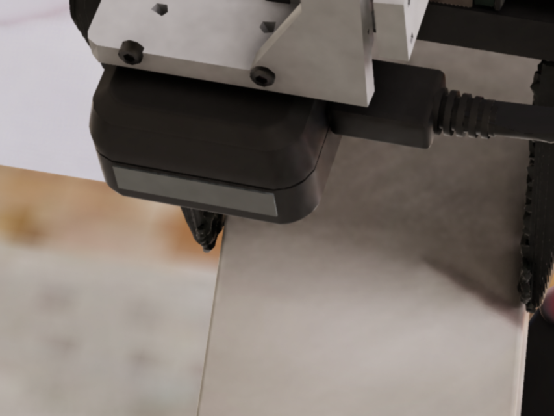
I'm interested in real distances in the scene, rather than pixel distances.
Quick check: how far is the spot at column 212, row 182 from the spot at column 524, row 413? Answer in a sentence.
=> Between the spot at column 212, row 182 and the spot at column 524, row 413, the distance is 17.6 cm.
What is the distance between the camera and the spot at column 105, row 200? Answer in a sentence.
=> The spot at column 105, row 200 sits 57.5 cm from the camera.
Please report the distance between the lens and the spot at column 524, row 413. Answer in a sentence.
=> The depth of the spot at column 524, row 413 is 51.2 cm.
